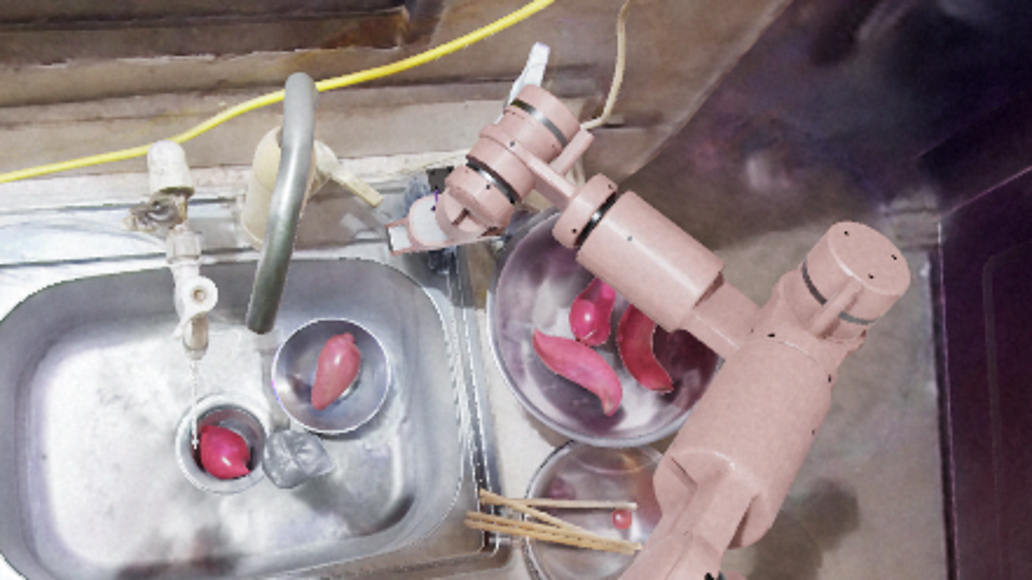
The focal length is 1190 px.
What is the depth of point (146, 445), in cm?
130.2
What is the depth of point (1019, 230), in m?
2.171
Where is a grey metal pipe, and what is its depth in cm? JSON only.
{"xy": [296, 160], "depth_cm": 82.0}
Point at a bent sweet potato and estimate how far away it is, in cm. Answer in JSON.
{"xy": [637, 361], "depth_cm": 122.1}
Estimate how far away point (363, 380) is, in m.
1.373
